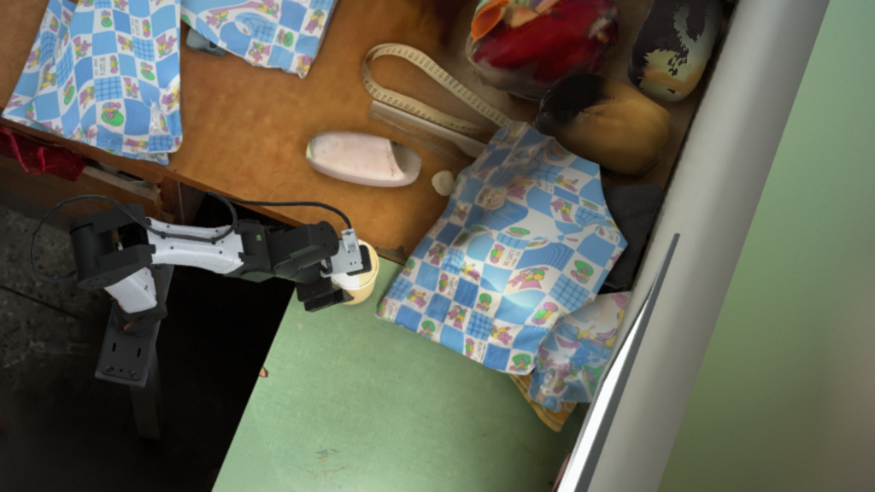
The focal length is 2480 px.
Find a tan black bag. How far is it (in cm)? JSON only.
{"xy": [610, 114], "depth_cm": 403.3}
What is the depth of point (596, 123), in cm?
402.5
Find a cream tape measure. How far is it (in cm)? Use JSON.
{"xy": [408, 54], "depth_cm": 415.3}
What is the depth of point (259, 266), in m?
3.73
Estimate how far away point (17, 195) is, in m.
4.80
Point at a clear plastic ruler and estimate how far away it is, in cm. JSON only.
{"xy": [394, 114], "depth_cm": 412.1}
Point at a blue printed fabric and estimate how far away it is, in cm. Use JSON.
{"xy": [108, 97], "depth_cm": 401.1}
